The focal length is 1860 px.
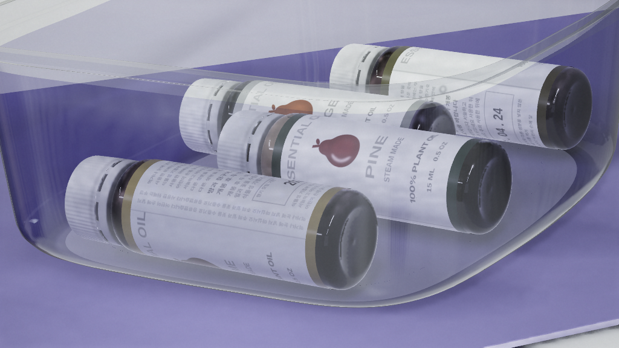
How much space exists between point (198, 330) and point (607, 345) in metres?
0.092

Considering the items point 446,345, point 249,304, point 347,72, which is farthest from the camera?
point 347,72

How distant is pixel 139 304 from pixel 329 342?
0.170 ft

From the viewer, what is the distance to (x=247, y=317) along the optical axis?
0.429m

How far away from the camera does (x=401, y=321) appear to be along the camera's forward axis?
423 millimetres

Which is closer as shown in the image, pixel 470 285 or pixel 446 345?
pixel 446 345

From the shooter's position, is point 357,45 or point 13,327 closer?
point 13,327

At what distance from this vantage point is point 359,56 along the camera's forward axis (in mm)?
559

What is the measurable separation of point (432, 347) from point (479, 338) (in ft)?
0.038

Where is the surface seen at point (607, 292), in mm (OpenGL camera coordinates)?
(69, -28, -434)

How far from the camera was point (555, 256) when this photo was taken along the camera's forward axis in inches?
18.04

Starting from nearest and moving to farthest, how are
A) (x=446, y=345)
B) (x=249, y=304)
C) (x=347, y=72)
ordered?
(x=446, y=345) < (x=249, y=304) < (x=347, y=72)

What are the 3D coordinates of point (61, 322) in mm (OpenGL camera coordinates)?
(-57, -34, -431)

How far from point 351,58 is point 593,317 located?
0.534ft

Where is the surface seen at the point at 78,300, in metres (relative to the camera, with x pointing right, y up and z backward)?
(-0.055, -0.030, -0.443)

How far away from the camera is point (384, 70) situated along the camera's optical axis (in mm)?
550

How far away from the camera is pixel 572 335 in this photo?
0.418 meters

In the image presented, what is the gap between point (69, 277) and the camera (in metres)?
0.458

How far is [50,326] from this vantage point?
42.9cm

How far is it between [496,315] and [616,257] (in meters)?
0.047

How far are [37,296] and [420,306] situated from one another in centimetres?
9.2

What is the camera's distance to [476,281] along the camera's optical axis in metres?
0.445
